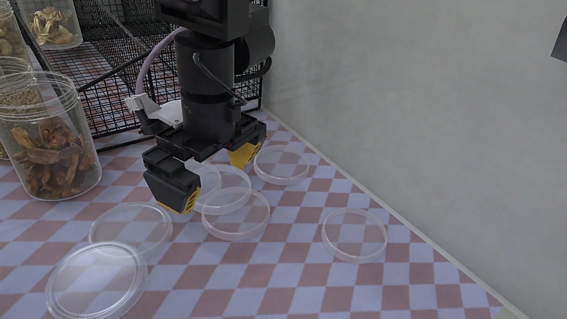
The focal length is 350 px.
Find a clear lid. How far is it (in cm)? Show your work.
Position in the image: (239, 228)
Endpoints: (209, 233), (269, 204)
Span in the image = sqrt((269 - 209)^2 + (233 - 204)^2) = 67 px
Real span: about 8.1 cm
Depth = focal length * real span / span in the image = 350 * 8.1 / 67 = 42.3 cm
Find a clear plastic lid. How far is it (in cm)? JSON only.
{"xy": [122, 280], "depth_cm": 34.8}
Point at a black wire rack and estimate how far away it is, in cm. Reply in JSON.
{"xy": [22, 24], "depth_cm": 59.2}
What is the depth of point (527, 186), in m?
0.36
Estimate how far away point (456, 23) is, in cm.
35.6
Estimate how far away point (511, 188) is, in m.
0.37
